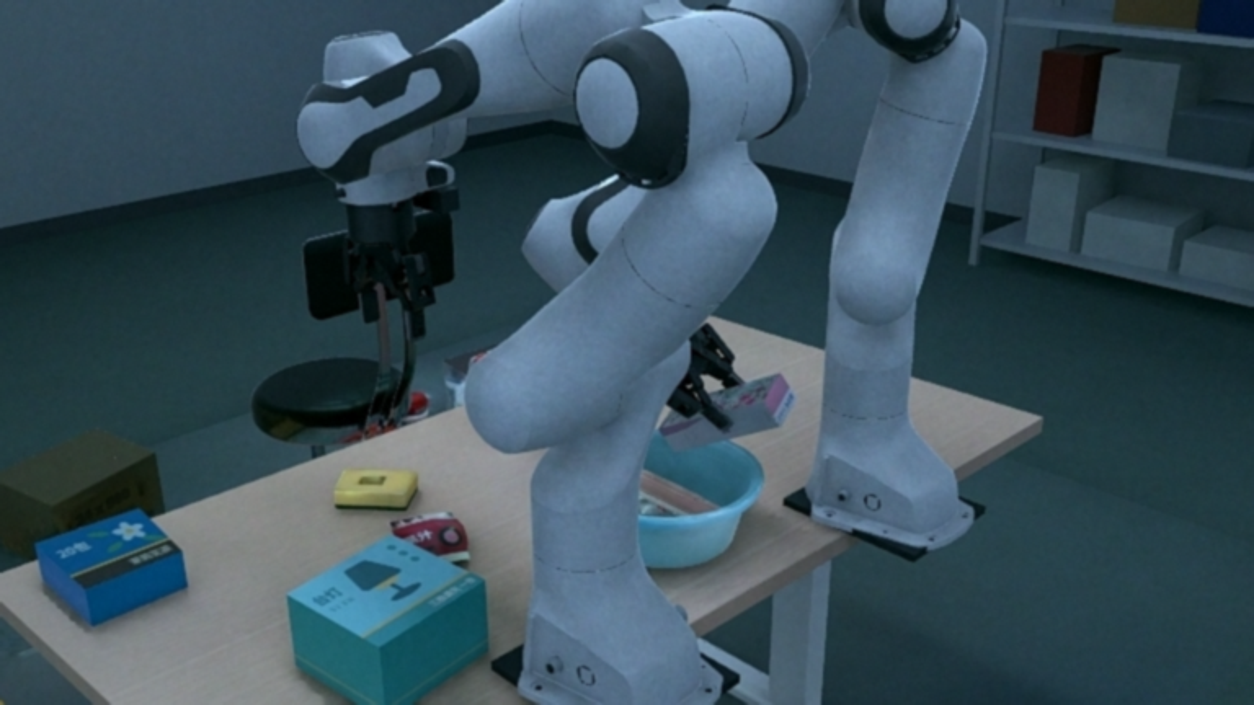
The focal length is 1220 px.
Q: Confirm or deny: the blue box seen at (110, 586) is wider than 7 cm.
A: Yep.
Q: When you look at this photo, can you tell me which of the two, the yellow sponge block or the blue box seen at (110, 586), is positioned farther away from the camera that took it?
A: The yellow sponge block.
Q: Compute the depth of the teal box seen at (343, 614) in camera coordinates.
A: 124 cm.
